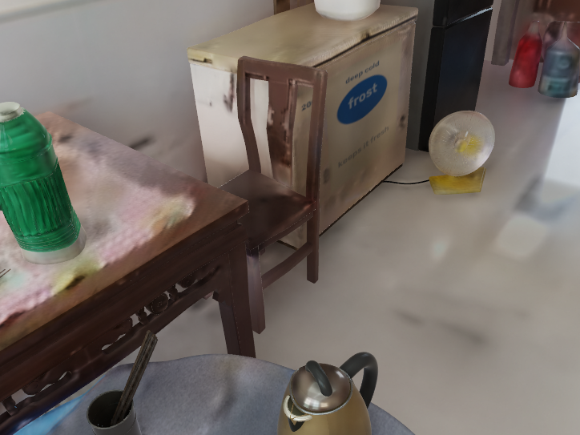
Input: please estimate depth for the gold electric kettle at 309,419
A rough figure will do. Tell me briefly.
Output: Roughly 0.8 meters.
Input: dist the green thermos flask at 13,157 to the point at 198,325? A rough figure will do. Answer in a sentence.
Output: That's roughly 1.2 meters.
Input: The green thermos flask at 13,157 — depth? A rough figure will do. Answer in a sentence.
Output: It's 1.0 meters away.
